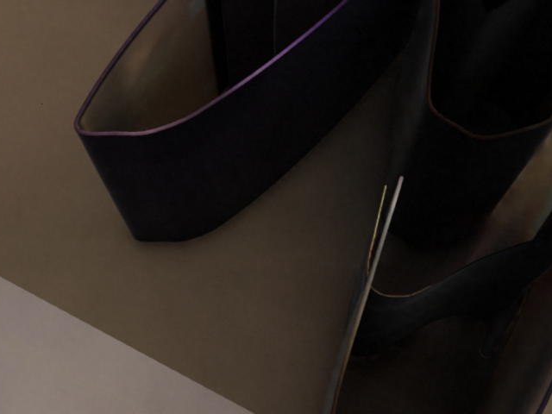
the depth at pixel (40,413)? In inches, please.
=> 25.8
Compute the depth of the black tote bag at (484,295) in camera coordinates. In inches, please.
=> 24.6
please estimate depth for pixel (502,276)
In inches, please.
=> 22.9
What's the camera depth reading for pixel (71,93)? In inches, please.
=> 30.2
